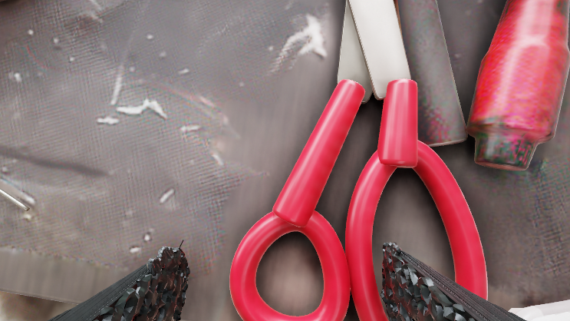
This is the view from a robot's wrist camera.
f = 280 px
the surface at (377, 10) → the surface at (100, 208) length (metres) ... 0.128
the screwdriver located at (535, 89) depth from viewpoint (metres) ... 0.083
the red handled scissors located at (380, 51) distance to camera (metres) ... 0.100
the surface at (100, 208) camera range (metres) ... 0.107
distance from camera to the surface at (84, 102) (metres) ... 0.109
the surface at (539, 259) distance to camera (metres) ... 0.103
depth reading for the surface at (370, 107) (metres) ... 0.107
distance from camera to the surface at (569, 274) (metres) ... 0.102
